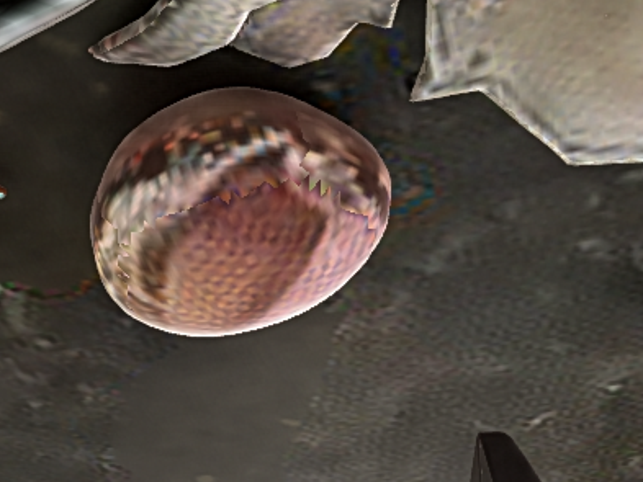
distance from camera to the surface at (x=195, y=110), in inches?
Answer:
Approximately 5.4 in.
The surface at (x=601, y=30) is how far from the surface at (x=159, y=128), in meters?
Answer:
Approximately 0.053 m.
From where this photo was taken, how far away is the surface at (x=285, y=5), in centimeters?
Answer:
Approximately 13.1 cm.
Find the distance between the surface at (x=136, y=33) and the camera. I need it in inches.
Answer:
Approximately 5.3 in.
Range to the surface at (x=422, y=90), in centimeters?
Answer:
Approximately 13.5 cm.
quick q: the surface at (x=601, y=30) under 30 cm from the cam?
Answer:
Yes.
